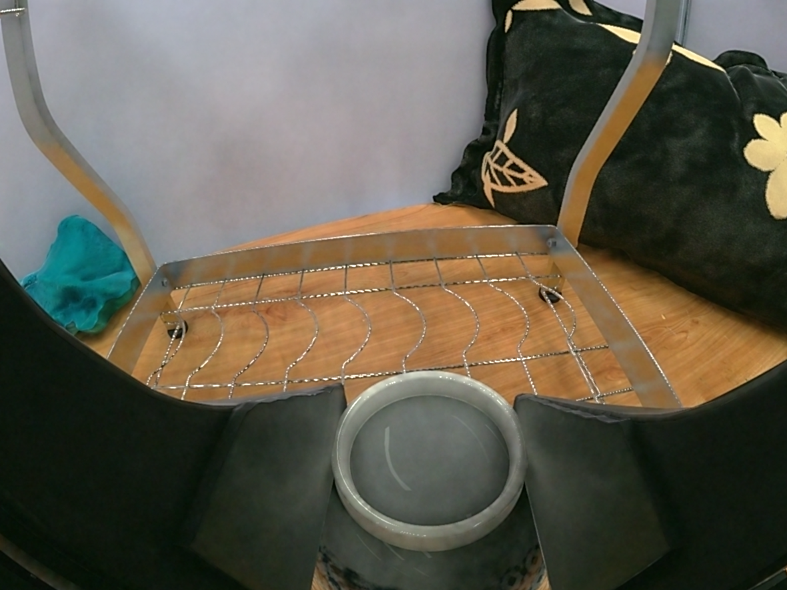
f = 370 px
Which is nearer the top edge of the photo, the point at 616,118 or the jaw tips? The point at 616,118 is nearer the top of the photo than the jaw tips.
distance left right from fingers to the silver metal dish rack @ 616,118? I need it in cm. Approximately 12.6 centimetres right.
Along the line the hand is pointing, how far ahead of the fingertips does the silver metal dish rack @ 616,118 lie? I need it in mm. It's 161 millimetres.
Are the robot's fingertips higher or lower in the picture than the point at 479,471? In the picture, the robot's fingertips appear higher than the point at 479,471.
